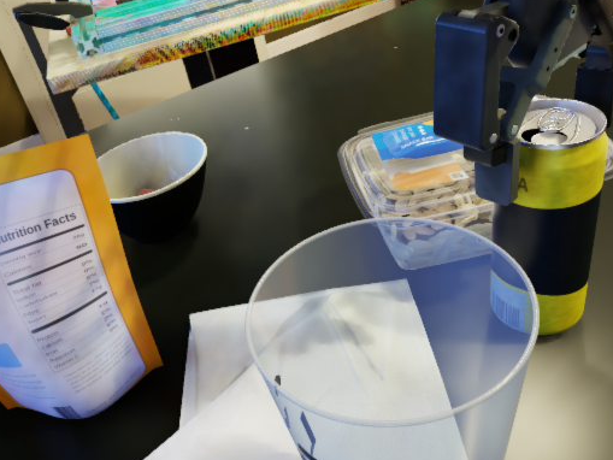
Query: The dried mango bag at [49, 230] is how far from the camera?
Result: 322 mm.
Query: Estimate depth: the translucent plastic cup at [373, 370].
Result: 276 mm.
Query: Can you tell if the surface at [107, 420] is closer to the camera than the surface at [339, 49]?
Result: Yes.
Query: Please give distance of the dried mango bag at [49, 230] from the translucent plastic cup at [373, 370].
Result: 188 mm.
